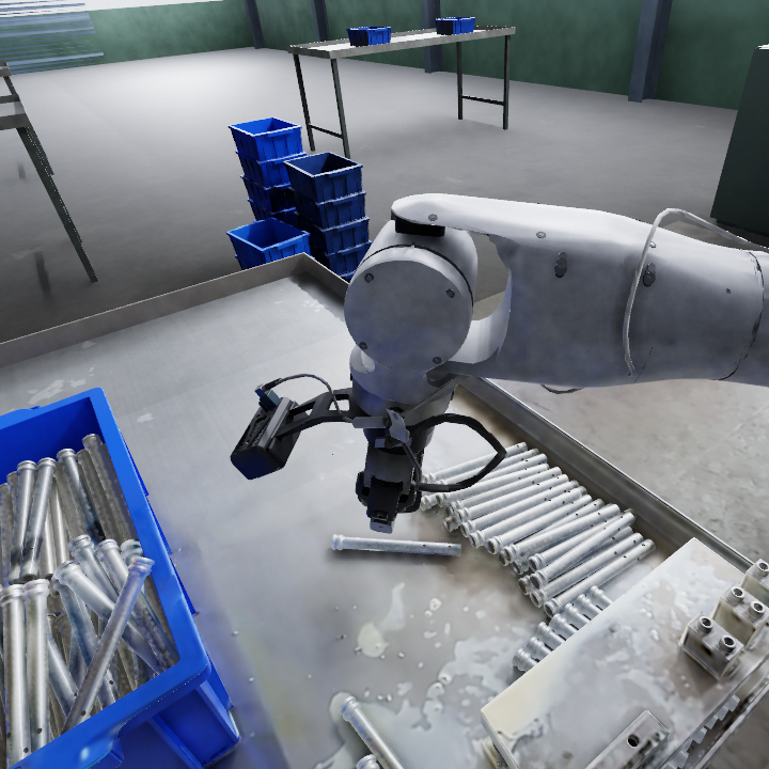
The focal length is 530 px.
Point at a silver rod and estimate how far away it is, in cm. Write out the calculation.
Location: (379, 546)
Edges: (331, 541), (461, 548)
Size in the image = √((461 − 331)² + (548 − 541)²) = 130 px
Physical size ≈ 12.9 cm
Depth = focal length × physical size ÷ size in the image = 530 × 12.9 ÷ 130 = 52.6 cm
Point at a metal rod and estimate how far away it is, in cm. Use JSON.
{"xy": [36, 671], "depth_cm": 33.7}
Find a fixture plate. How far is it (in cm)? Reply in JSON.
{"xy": [600, 712], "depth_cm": 35.9}
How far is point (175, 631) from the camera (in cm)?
33.4
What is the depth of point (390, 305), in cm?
30.0
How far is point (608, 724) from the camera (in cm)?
35.4
